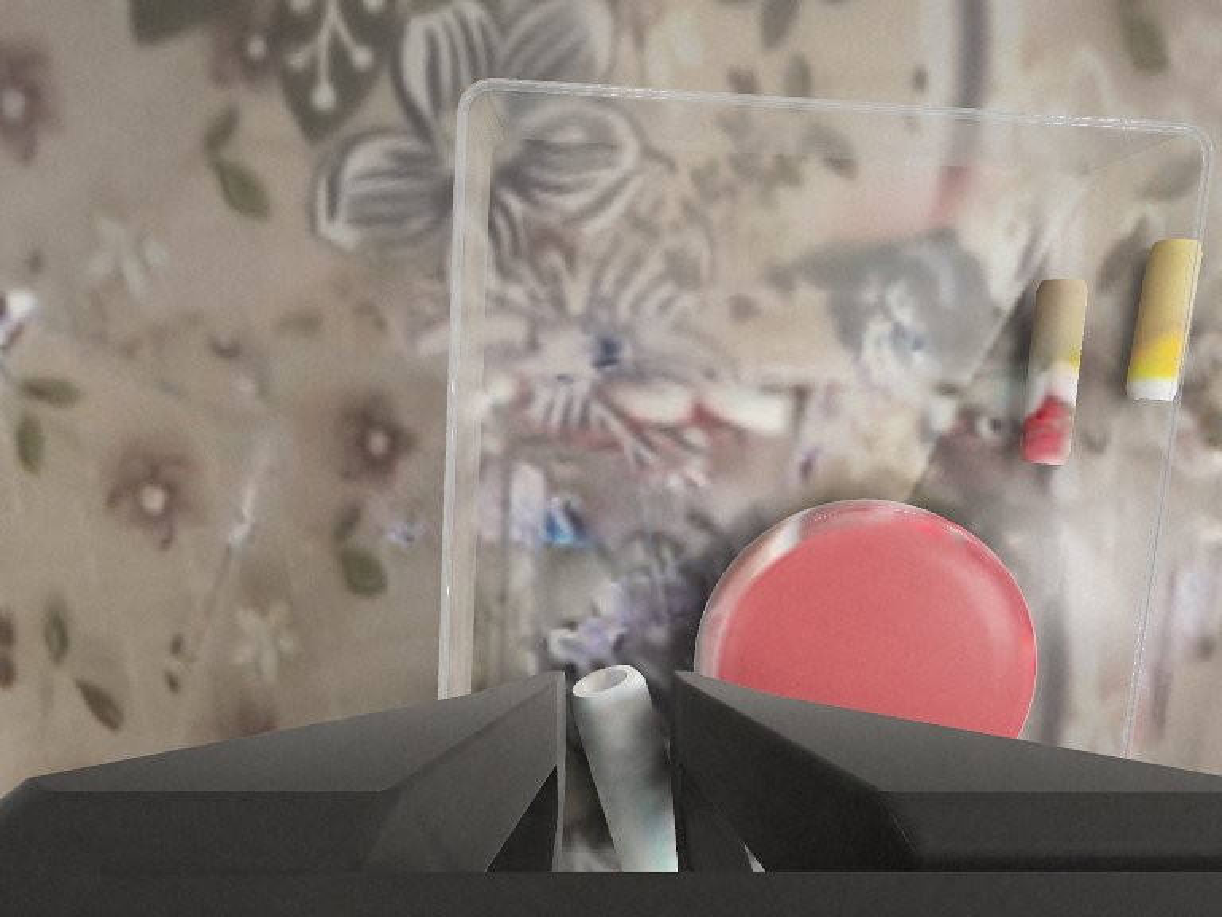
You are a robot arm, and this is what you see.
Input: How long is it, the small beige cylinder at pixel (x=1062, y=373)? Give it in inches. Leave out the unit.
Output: 1.0
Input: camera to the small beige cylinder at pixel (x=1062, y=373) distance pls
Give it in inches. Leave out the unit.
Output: 4.0
